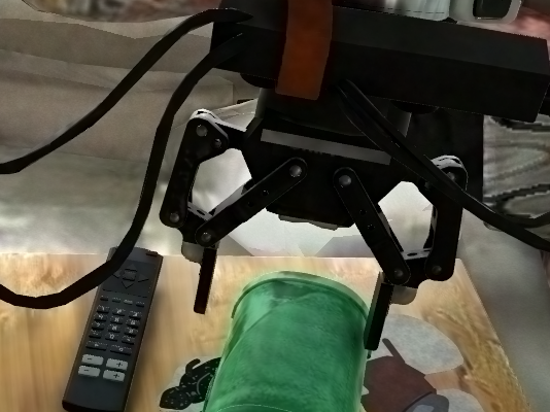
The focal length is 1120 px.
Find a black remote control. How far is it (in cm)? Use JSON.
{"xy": [106, 391], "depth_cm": 65.6}
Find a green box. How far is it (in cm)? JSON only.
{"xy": [303, 339], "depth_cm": 57.9}
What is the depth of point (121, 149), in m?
1.805
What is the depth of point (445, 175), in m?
0.444
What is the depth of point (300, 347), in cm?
57.4
